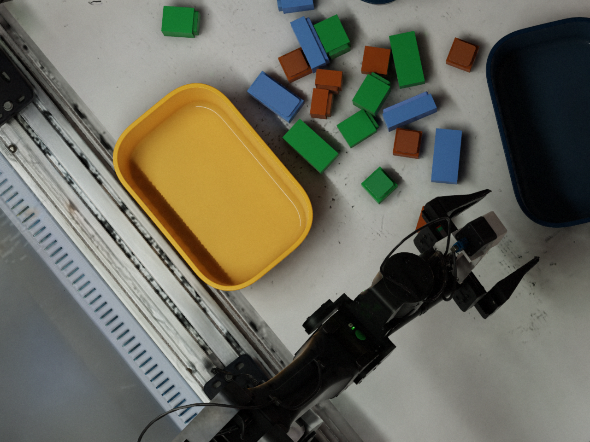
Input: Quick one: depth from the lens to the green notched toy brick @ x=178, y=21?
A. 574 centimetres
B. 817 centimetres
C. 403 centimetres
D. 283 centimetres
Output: D
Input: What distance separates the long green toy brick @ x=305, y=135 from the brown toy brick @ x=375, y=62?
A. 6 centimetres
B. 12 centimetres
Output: B
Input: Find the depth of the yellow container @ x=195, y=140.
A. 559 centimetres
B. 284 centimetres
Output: B
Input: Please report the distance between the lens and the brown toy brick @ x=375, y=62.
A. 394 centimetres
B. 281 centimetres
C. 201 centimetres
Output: B
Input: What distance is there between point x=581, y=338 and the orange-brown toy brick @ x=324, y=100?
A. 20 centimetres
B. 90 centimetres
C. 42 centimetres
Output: C
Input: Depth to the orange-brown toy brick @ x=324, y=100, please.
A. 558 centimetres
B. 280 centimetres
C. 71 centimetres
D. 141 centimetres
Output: B
